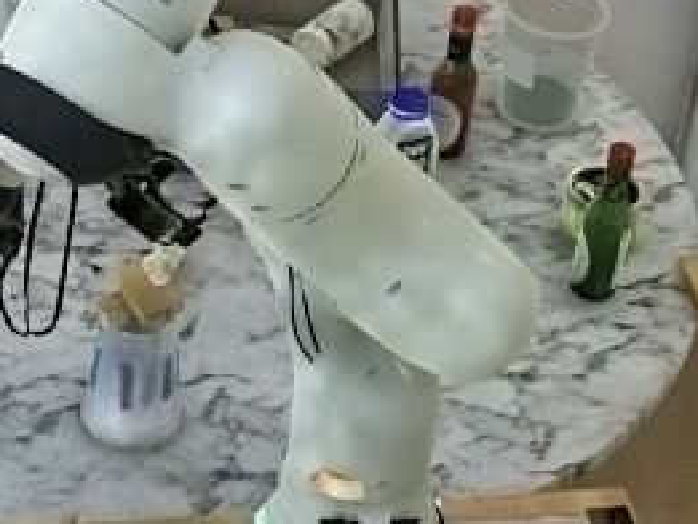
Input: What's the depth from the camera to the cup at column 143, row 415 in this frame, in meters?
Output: 2.36
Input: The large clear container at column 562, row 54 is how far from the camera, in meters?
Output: 2.77
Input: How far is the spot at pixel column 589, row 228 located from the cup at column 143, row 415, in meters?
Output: 0.50
